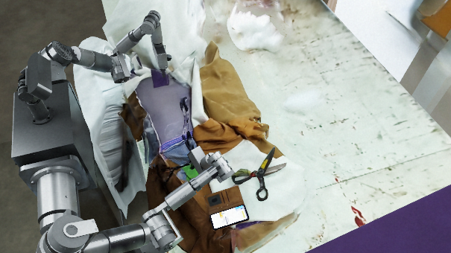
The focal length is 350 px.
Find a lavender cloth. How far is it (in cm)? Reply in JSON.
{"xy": [165, 129], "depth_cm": 167.2}
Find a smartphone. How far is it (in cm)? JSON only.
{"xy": [225, 213], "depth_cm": 153.7}
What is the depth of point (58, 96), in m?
1.118
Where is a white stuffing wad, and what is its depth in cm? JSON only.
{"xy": [303, 101], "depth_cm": 194.8}
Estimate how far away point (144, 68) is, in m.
1.916
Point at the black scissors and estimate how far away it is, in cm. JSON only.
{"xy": [267, 161], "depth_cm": 162.2}
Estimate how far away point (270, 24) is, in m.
2.283
